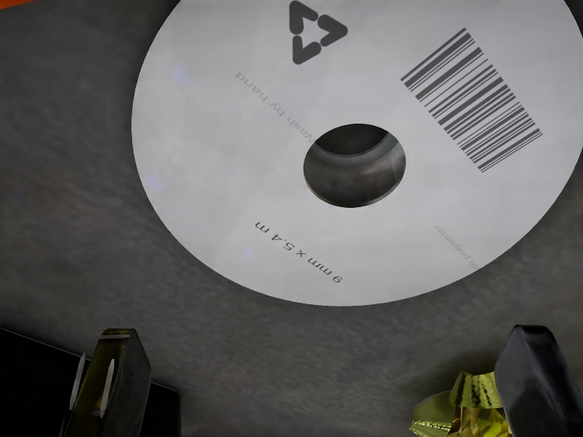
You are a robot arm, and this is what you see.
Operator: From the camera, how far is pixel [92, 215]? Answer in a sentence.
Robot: The camera depth at pixel [92, 215] is 12 cm.
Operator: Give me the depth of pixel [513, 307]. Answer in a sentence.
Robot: Looking through the camera, pixel [513, 307] is about 15 cm away.
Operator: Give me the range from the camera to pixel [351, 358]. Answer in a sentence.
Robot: Pixel [351, 358] sits 17 cm from the camera.
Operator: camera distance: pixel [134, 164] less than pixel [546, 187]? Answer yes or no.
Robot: no
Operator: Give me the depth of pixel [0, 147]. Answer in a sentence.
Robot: Measured from the camera, pixel [0, 147] is 11 cm away.
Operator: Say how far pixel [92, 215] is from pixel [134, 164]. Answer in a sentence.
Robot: The segment joining pixel [92, 215] and pixel [134, 164] has a length of 2 cm.
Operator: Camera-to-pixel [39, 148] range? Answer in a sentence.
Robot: Pixel [39, 148] is at a depth of 11 cm.
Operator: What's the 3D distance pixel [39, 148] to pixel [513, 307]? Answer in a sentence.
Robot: A straight line from pixel [39, 148] to pixel [513, 307] would be 14 cm long.
